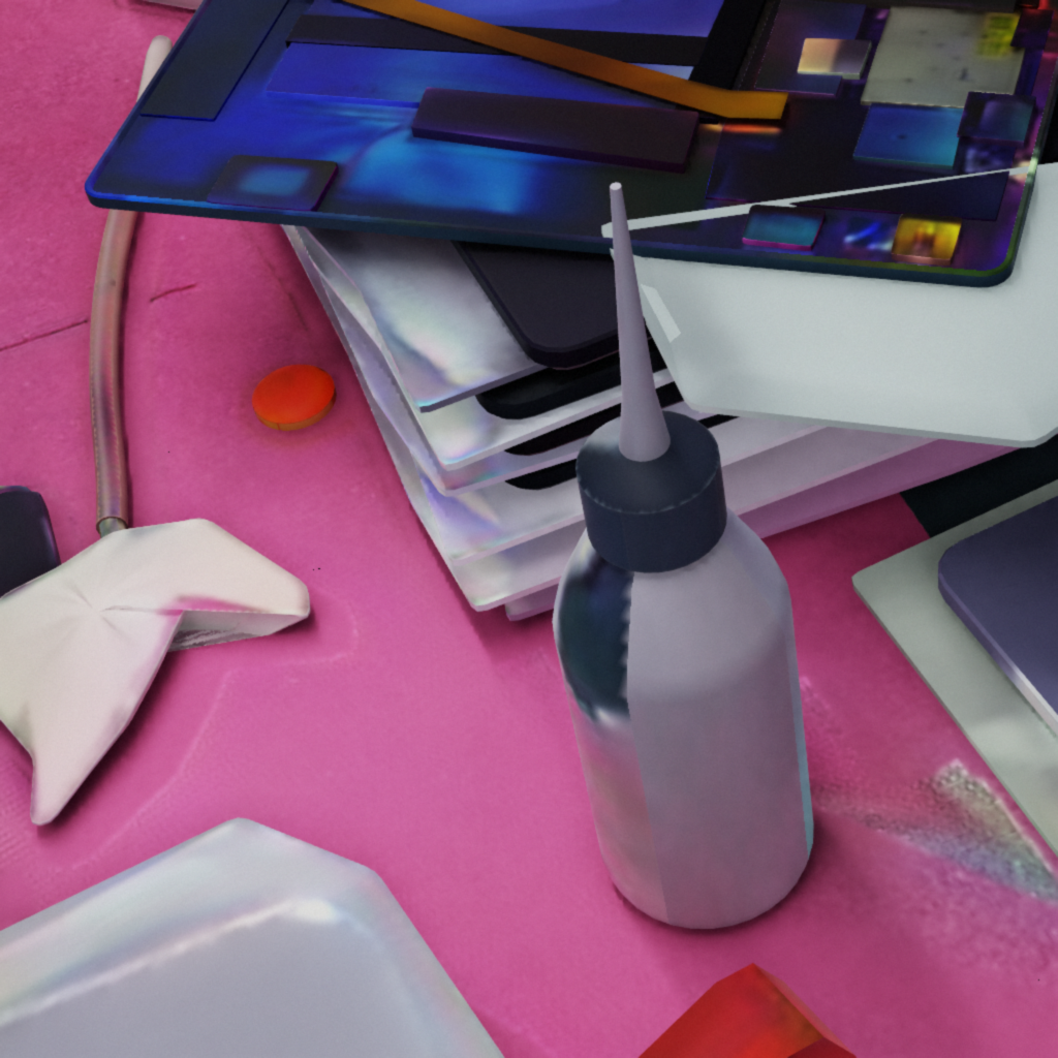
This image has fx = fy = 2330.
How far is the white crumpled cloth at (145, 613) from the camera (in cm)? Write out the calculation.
Real size: about 7.8 cm
Opposite edges: (5, 725), (239, 539)
Size in the image = sqrt((239 - 5)^2 + (725 - 539)^2) = 299 px
Distance from the camera = focal length * real size / size in the image = 2330 * 7.8 / 299 = 60.8 cm
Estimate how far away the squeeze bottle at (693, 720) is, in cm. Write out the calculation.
Real size: about 4.8 cm
Opposite edges: (576, 738), (801, 705)
Size in the image = sqrt((801 - 576)^2 + (738 - 705)^2) = 227 px
Distance from the camera = focal length * real size / size in the image = 2330 * 4.8 / 227 = 49.3 cm
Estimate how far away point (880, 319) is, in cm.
54.3
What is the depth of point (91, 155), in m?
0.765
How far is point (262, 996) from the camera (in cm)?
50.0
